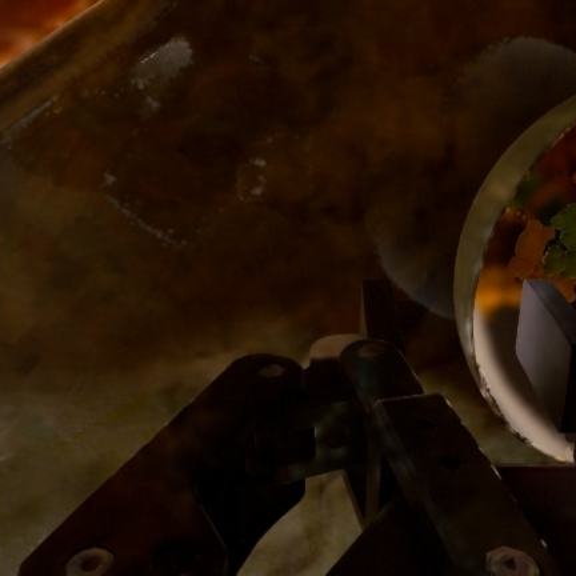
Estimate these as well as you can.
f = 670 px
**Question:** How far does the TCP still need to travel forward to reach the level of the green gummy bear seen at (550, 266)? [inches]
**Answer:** Approximately 2.4in.

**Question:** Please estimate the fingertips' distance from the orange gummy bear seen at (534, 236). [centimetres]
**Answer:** Approximately 7.0cm.

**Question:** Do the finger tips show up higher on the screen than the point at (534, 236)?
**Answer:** No.

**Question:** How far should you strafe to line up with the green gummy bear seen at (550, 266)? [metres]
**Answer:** Right: 0.045m.

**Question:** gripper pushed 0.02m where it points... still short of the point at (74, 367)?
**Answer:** Yes.

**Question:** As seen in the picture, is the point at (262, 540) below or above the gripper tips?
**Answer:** Below.

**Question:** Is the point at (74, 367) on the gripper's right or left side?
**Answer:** Left.

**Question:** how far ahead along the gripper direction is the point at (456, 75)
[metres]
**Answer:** Approximately 0.062m.

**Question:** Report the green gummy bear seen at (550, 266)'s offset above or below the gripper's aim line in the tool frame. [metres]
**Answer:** Down: 0.011m.

